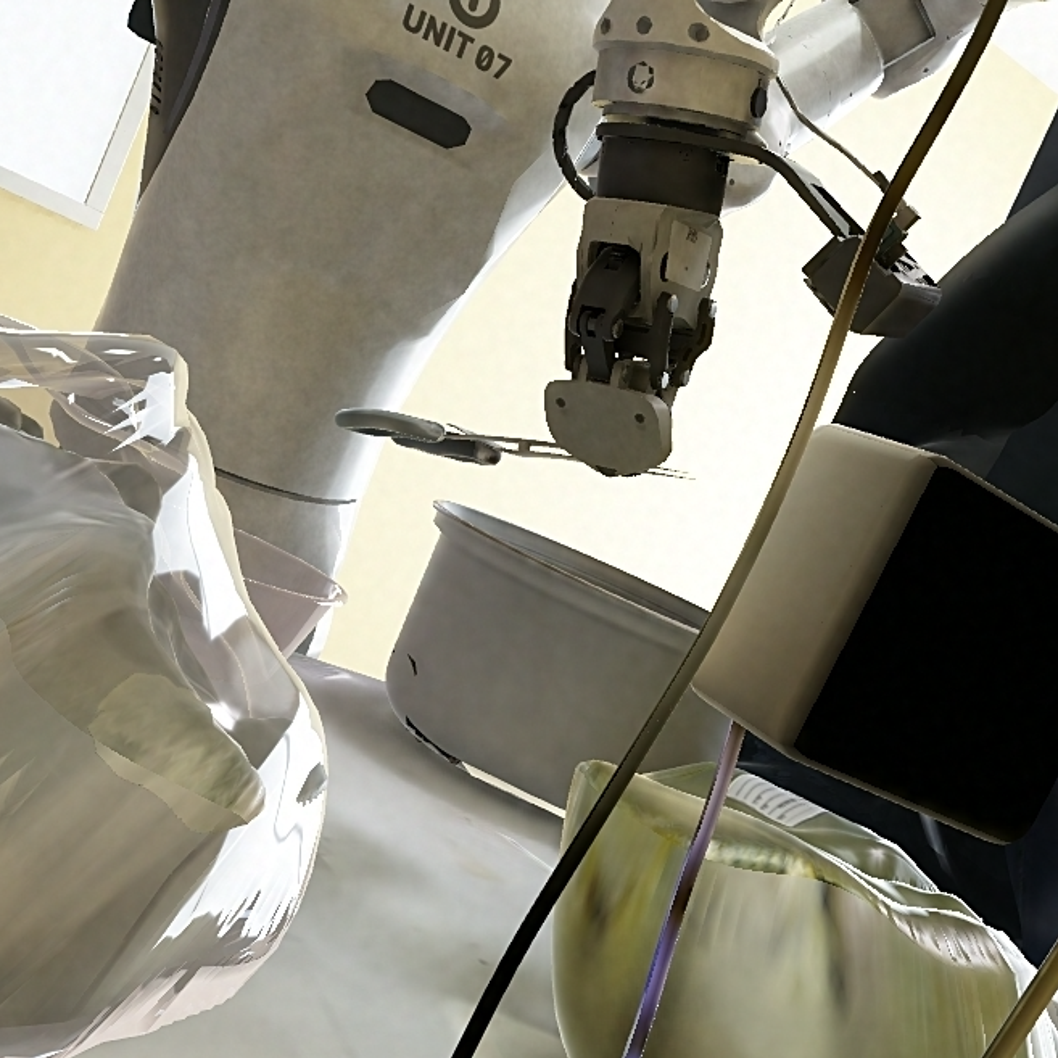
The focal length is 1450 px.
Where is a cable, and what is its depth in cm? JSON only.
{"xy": [834, 338], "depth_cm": 31.2}
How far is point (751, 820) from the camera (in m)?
0.509
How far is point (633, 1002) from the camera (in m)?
0.435
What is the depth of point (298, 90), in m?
0.876
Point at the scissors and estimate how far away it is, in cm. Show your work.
Pixel: (388, 422)
Edge pixels: (334, 418), (542, 458)
Span in pixels = sqrt((542 - 334)**2 + (458 - 418)**2) = 212 px
Real span ~ 10.8 cm
Distance from the camera = focal length * real span / span in pixels = 1450 * 10.8 / 212 = 73.9 cm
